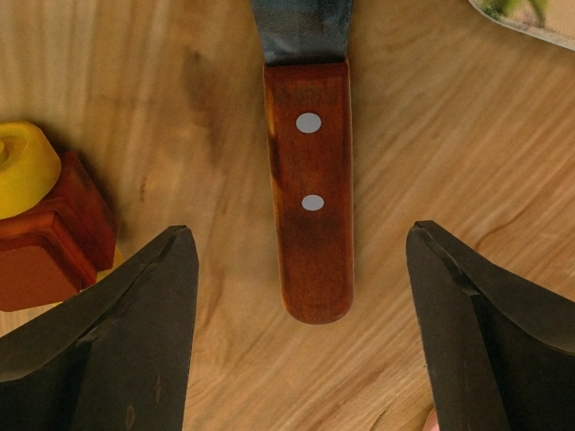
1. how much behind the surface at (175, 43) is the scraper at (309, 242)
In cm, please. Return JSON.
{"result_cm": 3.8}
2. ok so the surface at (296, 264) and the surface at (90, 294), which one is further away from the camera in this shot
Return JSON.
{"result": "surface at (296, 264)"}
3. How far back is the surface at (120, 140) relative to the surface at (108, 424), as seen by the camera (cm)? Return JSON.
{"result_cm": 9.6}
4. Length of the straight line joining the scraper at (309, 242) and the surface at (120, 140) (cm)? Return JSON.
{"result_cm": 6.8}
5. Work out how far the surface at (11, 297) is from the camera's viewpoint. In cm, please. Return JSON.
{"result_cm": 18.1}
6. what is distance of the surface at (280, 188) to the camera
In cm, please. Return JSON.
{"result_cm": 18.2}
